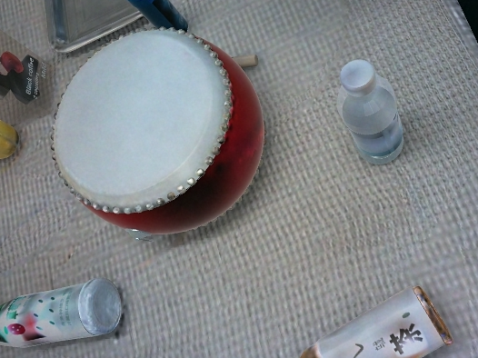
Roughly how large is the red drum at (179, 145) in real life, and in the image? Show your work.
True span ≈ 23.9 cm
Edges: (73, 75), (248, 191)
Apparent span = √((248 - 73)² + (191 - 75)²) = 210 px
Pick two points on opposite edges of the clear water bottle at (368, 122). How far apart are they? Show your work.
True span ≈ 5.0 cm
Edges: (349, 129), (397, 112)
Apparent span = √((397 - 349)² + (129 - 112)²) = 51 px
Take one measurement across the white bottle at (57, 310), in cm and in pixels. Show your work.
True span ≈ 6.0 cm
Edges: (53, 290), (64, 340)
Apparent span = √((64 - 53)² + (340 - 290)²) = 51 px
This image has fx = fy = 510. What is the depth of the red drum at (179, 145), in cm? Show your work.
Distance from the camera = focal length · true span / apparent span = 510 · 23.9 / 210 = 58.0 cm
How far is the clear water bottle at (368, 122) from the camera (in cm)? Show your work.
Distance from the camera = focal length · true span / apparent span = 510 · 5.0 / 51 = 50.0 cm
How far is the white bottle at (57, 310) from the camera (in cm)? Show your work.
Distance from the camera = focal length · true span / apparent span = 510 · 6.0 / 51 = 60.0 cm
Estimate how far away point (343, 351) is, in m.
0.480
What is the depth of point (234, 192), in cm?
56.5
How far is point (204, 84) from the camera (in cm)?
53.5
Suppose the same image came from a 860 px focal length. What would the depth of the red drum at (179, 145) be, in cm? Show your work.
Distance from the camera = focal length · true span / apparent span = 860 · 23.9 / 210 = 97.9 cm
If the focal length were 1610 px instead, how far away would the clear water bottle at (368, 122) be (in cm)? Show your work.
Distance from the camera = focal length · true span / apparent span = 1610 · 5.0 / 51 = 157.8 cm
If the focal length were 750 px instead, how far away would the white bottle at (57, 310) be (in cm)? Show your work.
Distance from the camera = focal length · true span / apparent span = 750 · 6.0 / 51 = 88.2 cm
